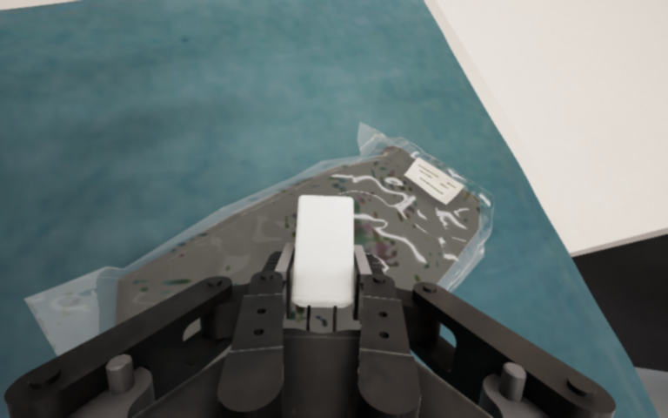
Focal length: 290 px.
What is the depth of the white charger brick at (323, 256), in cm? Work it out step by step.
Actual size: about 5.1 cm
Endpoints: (322, 307), (325, 196)
Apparent size = sqrt((325 - 322)^2 + (307 - 196)^2) = 111 px
Distance = focal length * actual size / apparent size = 290 * 5.1 / 111 = 13.3 cm
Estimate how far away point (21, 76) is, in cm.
24.9
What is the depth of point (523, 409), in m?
0.068
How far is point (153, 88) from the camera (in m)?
0.252
